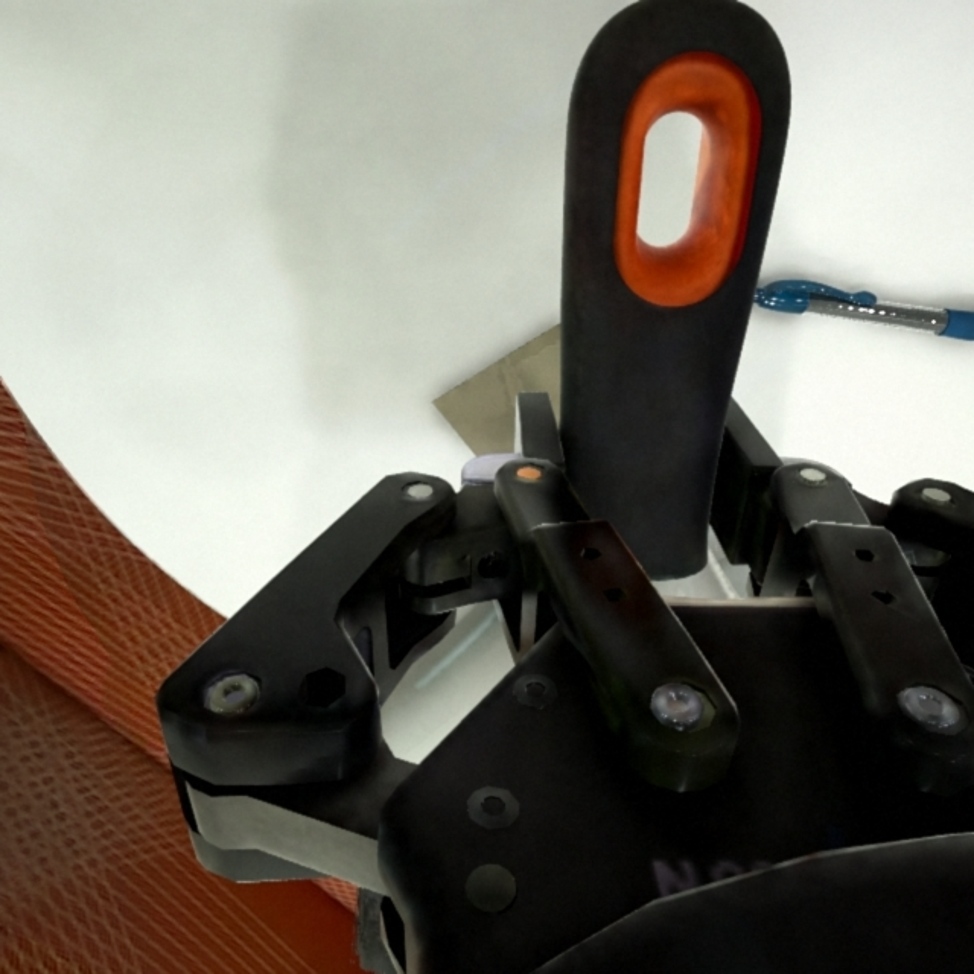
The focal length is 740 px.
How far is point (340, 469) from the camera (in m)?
0.347
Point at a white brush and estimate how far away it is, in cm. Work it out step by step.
Location: (626, 355)
Opposite edges: (561, 283), (753, 303)
Size in the image = √((753 − 561)² + (303 − 283)²) = 193 px
Real size ≈ 3.4 cm
Distance = focal length × real size ÷ size in the image = 740 × 3.4 ÷ 193 = 13.0 cm
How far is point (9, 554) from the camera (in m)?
0.694
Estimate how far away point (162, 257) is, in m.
0.297
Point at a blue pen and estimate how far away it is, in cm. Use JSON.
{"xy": [863, 308], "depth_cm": 30.1}
